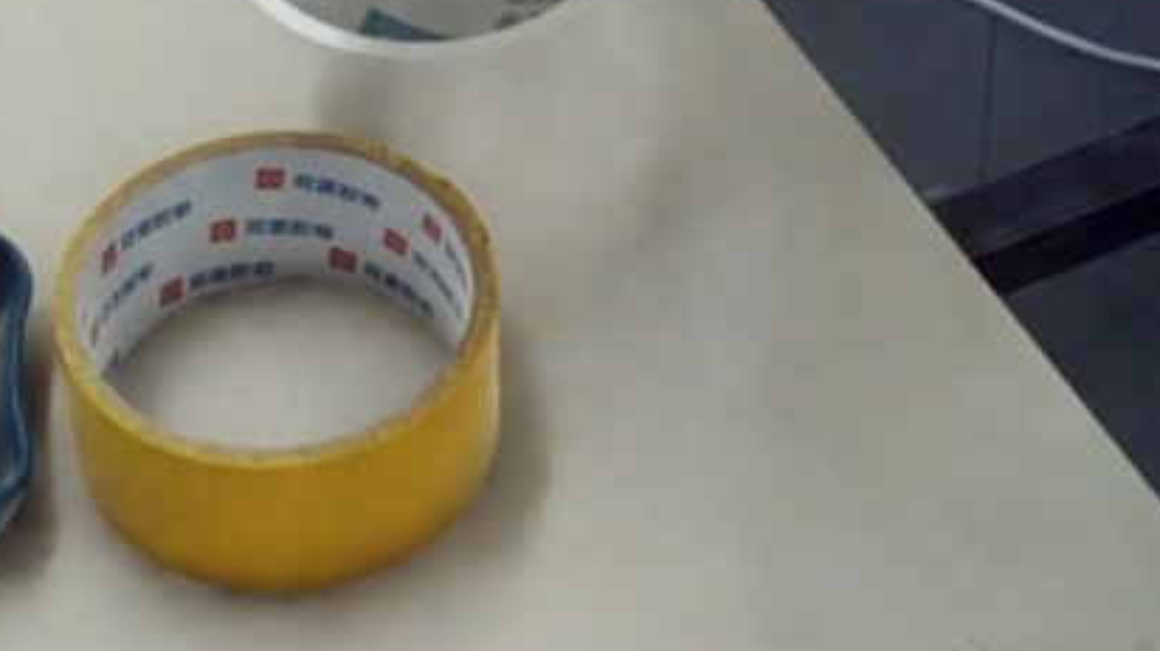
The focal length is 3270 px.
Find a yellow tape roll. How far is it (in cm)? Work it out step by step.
Pixel: (356, 209)
Edge pixels: (275, 130), (275, 591)
Size in the image = 591 - 130 = 461 px
Real size: about 9.5 cm
Distance from the camera = focal length * real size / size in the image = 3270 * 9.5 / 461 = 67.4 cm
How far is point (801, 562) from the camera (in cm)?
63.8
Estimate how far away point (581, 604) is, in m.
0.635
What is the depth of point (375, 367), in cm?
67.7
